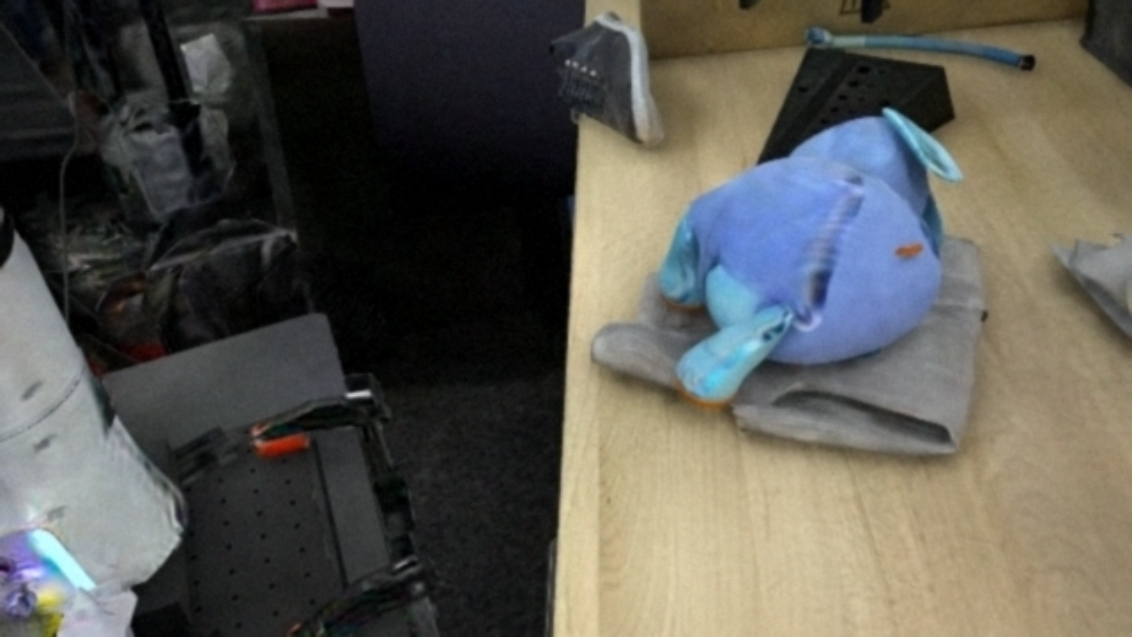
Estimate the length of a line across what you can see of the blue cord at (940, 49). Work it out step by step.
Actual size ≈ 22.1 cm
Opposite edges: (804, 33), (1034, 60)
Size in the image = √((1034 − 804)² + (60 − 33)²) = 232 px
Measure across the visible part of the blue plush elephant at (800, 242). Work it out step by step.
Actual size ≈ 13.2 cm
Opposite edges: (762, 164), (858, 357)
Size in the image = √((858 − 762)² + (357 − 164)²) = 216 px
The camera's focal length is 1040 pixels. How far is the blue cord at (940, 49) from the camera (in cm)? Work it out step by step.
Distance from the camera = focal length × actual size ÷ size in the image = 1040 × 22.1 ÷ 232 = 99.1 cm
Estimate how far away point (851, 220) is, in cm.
56.3
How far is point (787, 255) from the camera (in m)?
0.569
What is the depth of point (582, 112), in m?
1.017
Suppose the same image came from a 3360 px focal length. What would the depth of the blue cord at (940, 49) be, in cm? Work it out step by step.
Distance from the camera = focal length × actual size ÷ size in the image = 3360 × 22.1 ÷ 232 = 320.1 cm
